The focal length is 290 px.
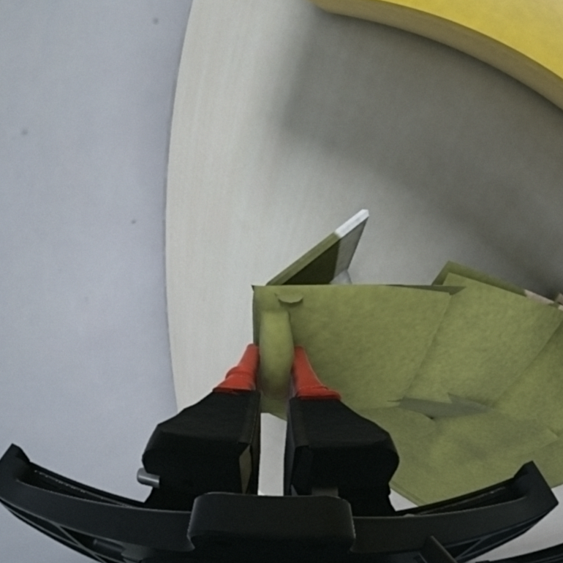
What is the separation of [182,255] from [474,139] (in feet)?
1.095

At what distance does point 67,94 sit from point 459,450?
46.5 centimetres

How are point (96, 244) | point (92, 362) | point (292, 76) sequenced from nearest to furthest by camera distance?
1. point (292, 76)
2. point (96, 244)
3. point (92, 362)

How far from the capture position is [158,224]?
34.6 centimetres

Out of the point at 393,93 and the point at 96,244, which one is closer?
the point at 393,93

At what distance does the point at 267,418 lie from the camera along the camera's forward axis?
394 mm

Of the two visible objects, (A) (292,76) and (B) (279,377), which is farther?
(A) (292,76)

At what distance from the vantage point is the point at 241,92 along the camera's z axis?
0.205m

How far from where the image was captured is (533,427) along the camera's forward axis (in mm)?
132

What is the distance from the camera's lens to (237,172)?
0.244 meters

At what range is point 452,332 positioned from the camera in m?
0.123

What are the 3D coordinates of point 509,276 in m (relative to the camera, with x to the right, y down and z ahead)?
(0.140, -0.003, 0.139)

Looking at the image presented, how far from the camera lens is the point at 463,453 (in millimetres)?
193

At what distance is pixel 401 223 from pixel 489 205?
59 mm

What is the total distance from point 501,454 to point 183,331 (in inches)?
17.78

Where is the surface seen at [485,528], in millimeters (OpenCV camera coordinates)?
(44, 52, 34)

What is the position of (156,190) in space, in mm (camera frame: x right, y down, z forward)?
(-149, -109, 314)

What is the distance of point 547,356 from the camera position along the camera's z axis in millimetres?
118

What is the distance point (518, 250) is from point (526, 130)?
0.070 meters

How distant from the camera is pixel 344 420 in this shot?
67 millimetres

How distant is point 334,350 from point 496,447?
19.1cm

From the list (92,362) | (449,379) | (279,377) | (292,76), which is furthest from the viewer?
(92,362)

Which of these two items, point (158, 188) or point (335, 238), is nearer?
point (335, 238)
